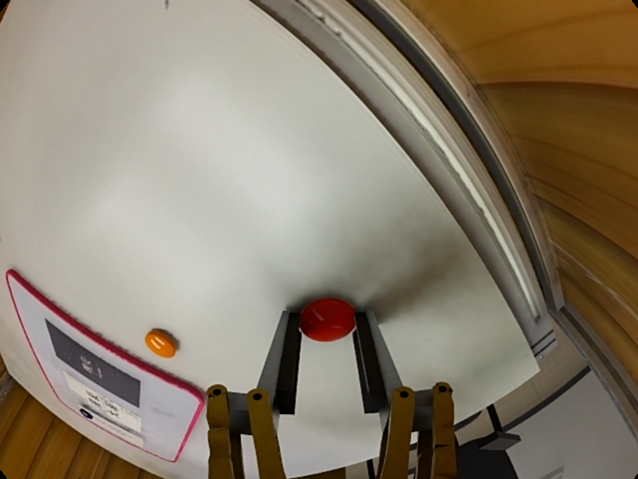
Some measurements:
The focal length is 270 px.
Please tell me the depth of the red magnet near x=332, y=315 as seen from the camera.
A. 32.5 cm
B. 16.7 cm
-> B
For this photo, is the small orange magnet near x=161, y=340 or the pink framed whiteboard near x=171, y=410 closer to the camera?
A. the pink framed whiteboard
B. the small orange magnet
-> B
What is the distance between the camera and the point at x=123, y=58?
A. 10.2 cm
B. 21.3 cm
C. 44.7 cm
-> A
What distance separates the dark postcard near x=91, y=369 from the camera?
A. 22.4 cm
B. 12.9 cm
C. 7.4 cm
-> A
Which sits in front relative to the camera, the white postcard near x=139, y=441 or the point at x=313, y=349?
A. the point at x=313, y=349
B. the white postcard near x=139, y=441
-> A
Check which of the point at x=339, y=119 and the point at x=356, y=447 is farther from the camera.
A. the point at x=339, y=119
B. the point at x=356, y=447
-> B
